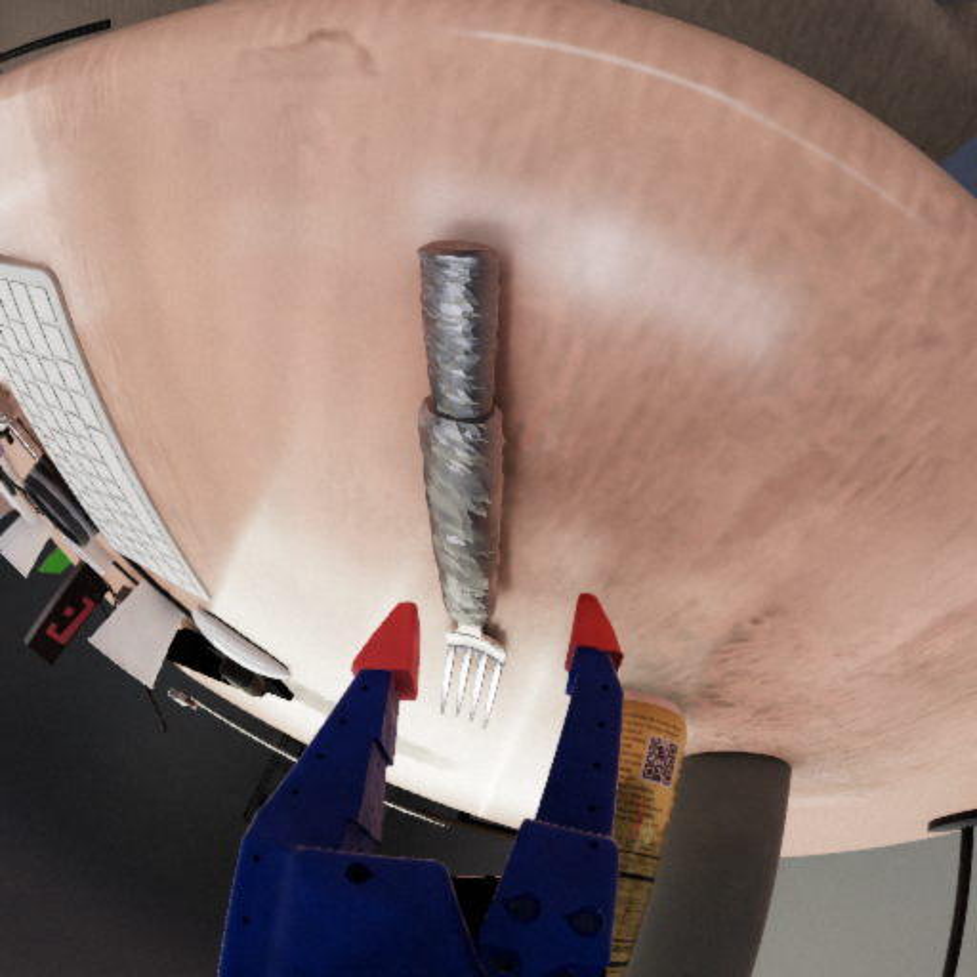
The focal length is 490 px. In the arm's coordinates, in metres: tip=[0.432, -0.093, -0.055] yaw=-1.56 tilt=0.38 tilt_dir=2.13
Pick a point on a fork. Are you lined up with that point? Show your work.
Fork: pixel (451, 481)
Spot straight below the gripper: (484, 583)
Error right in the picture ~ -0.007 m
Error up in the picture ~ 0.042 m
Picture right, in the arm's axes = (cos(yaw), sin(yaw)) = (cos(-1.56), sin(-1.56)) = (0.011, -1.000)
Picture up, in the arm's axes = (-sin(yaw), cos(yaw)) = (1.000, 0.011)
Move = error right * picture right + error up * picture up = -0.007 * (0.011, -1.000) + 0.042 * (1.000, 0.011) = (0.042, 0.007) m
New position = tip + move = (0.432, -0.093) + (0.042, 0.007) = (0.474, -0.086) m
Length of the move = sqrt(0.042**2 + 0.007**2) = 0.043 m
Lined up (within 0.02 m)? 0.043 >= 0.02, so no
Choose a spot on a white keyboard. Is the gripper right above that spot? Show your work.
White keyboard: pixel (90, 430)
Spot straight below the gripper: (484, 583)
Error right in the picture ~ -0.208 m
Error up in the picture ~ 0.001 m
Picture right, in the arm's axes = (cos(yaw), sin(yaw)) = (cos(-1.56), sin(-1.56)) = (0.011, -1.000)
Picture up, in the arm's axes = (-sin(yaw), cos(yaw)) = (1.000, 0.011)
Move = error right * picture right + error up * picture up = -0.208 * (0.011, -1.000) + 0.001 * (1.000, 0.011) = (-0.001, 0.208) m
New position = tip + move = (0.432, -0.093) + (-0.001, 0.208) = (0.431, 0.115) m
Length of the move = sqrt((-0.001)**2 + 0.208**2) = 0.208 m
Lined up (within 0.02 m)? 0.208 >= 0.02, so no
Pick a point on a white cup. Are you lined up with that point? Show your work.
White cup: pixel (149, 626)
Spot straight below the gripper: (484, 583)
Error right in the picture ~ -0.329 m
Error up in the picture ~ -0.246 m
Picture right, in the arm's axes = (cos(yaw), sin(yaw)) = (cos(-1.56), sin(-1.56)) = (0.011, -1.000)
Picture up, in the arm's axes = (-sin(yaw), cos(yaw)) = (1.000, 0.011)
Move = error right * picture right + error up * picture up = -0.329 * (0.011, -1.000) + (-0.246) * (1.000, 0.011) = (-0.250, 0.326) m
New position = tip + move = (0.432, -0.093) + (-0.250, 0.326) = (0.182, 0.233) m
Length of the move = sqrt((-0.250)**2 + 0.326**2) = 0.411 m
Lined up (within 0.02 m)? 0.411 >= 0.02, so no
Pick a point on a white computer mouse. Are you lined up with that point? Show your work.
White computer mouse: pixel (231, 647)
Spot straight below the gripper: (484, 583)
Error right in the picture ~ -0.232 m
Error up in the picture ~ -0.246 m
Picture right, in the arm's axes = (cos(yaw), sin(yaw)) = (cos(-1.56), sin(-1.56)) = (0.011, -1.000)
Picture up, in the arm's axes = (-sin(yaw), cos(yaw)) = (1.000, 0.011)
Move = error right * picture right + error up * picture up = -0.232 * (0.011, -1.000) + (-0.246) * (1.000, 0.011) = (-0.249, 0.229) m
New position = tip + move = (0.432, -0.093) + (-0.249, 0.229) = (0.183, 0.136) m
Length of the move = sqrt((-0.249)**2 + 0.229**2) = 0.338 m
Lined up (within 0.02 m)? 0.338 >= 0.02, so no
